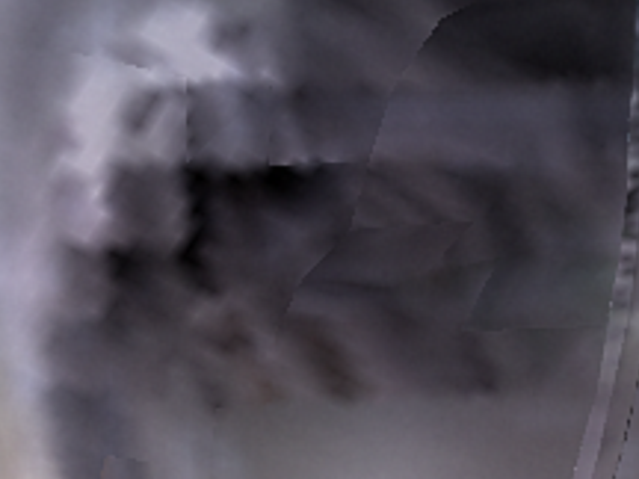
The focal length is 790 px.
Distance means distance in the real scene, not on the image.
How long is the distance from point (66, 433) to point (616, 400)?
0.026 metres

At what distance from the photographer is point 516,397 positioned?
0.037 meters

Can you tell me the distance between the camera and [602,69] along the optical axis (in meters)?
0.034

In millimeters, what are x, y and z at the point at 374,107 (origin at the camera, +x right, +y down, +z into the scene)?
(2, -5, 33)

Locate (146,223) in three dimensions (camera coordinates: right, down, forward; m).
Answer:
(-0.007, -0.001, 0.033)

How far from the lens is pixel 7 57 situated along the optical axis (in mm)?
33

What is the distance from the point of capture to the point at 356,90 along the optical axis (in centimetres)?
3.3

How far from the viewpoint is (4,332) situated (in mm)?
36

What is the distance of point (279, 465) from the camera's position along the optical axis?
3.6cm

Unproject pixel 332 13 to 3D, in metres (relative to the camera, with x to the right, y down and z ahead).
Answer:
(0.001, -0.009, 0.032)

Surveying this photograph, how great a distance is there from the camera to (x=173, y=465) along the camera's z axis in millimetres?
36

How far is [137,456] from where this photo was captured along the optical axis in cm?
3.6

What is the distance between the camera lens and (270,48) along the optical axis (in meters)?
0.032
